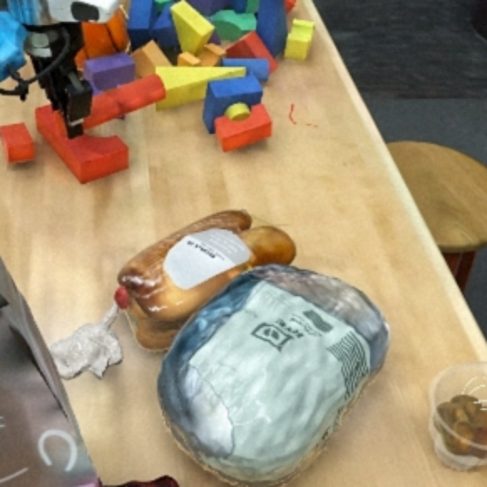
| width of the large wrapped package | 175 mm |
